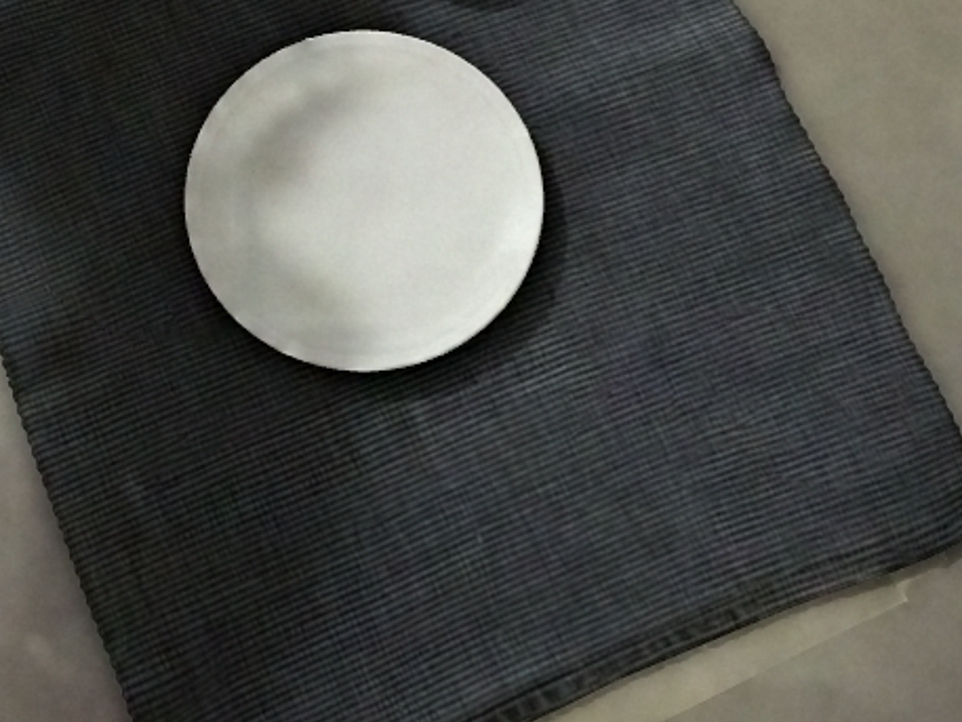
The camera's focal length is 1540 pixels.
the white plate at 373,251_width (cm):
14.0
